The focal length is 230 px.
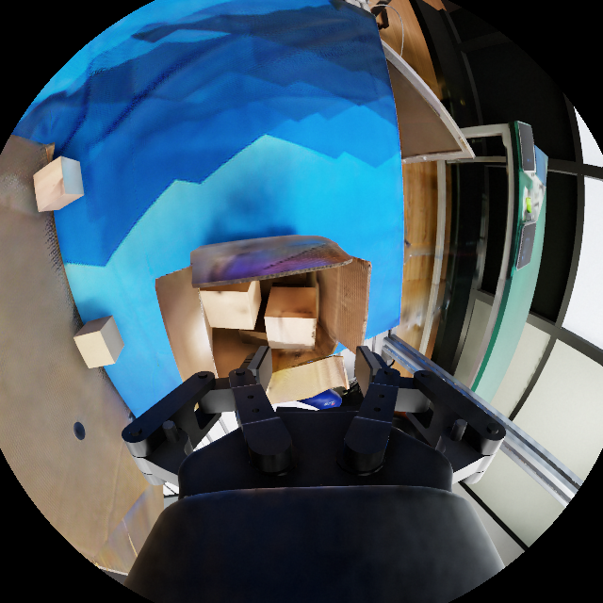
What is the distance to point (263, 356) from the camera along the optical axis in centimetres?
13.2

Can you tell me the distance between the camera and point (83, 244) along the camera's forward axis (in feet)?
0.647

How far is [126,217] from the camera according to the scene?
0.213 metres

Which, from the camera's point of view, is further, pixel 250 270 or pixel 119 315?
pixel 119 315

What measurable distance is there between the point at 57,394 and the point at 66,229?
0.672 ft

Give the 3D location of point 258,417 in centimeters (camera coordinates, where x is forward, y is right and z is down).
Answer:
(6.8, -1.4, 3.8)

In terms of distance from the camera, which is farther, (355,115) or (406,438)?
(355,115)

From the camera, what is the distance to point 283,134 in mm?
245

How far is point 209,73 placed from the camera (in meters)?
0.176

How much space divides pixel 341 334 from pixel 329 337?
0.029 m

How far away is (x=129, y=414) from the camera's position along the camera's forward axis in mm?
286

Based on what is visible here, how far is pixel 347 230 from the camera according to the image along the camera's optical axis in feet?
1.075

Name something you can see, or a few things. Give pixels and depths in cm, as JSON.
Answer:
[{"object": "wooden block", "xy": [296, 325], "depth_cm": 21.9}]

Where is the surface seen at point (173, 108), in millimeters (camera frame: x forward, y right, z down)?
(183, -157, -237)

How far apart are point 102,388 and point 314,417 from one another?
35.1cm

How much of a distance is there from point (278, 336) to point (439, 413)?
0.174m

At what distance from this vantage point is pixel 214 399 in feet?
0.330

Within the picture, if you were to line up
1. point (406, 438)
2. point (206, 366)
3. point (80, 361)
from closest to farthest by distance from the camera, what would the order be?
1. point (406, 438)
2. point (206, 366)
3. point (80, 361)
